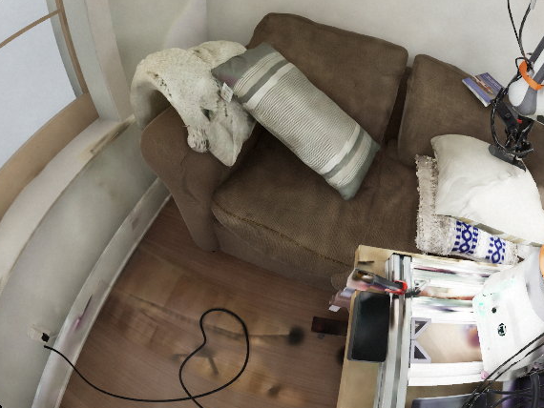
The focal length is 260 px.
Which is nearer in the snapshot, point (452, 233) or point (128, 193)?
point (452, 233)

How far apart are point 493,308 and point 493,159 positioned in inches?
20.16

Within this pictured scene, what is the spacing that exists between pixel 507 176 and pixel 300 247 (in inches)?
26.04

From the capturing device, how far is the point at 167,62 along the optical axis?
1.930ft

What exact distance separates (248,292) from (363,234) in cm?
61.9

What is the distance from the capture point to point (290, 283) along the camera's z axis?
1.158 meters

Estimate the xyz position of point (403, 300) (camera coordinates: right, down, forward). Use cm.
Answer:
(21.2, 16.4, 36.7)

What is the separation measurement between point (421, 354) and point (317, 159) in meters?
0.640

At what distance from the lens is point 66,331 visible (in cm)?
83.2

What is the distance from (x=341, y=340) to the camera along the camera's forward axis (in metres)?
0.989

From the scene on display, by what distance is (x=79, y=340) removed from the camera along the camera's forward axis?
916 mm

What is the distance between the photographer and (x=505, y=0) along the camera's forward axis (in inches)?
19.41

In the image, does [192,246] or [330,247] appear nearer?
[330,247]

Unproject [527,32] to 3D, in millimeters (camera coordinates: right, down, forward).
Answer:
(1084, -759, 530)

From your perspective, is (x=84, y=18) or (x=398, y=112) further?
(x=398, y=112)

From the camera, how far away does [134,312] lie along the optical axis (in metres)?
1.057

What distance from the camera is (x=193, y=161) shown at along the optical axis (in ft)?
2.360
